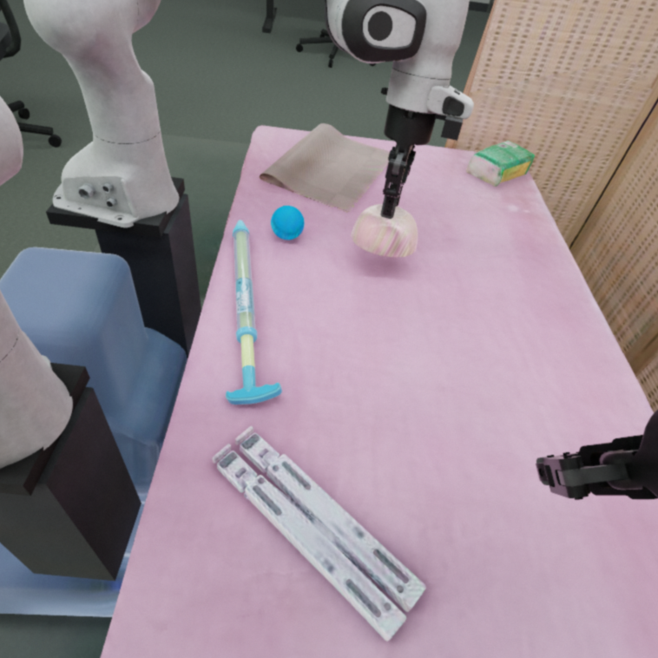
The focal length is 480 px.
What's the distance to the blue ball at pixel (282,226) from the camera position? Estimated at 886mm.
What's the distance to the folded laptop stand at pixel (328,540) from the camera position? Estimated at 532mm.
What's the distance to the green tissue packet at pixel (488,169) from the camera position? Estimated at 1153mm.
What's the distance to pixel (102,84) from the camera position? Estimated at 718mm.
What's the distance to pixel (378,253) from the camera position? Estimated at 821mm.
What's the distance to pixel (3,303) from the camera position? Estimated at 478mm.
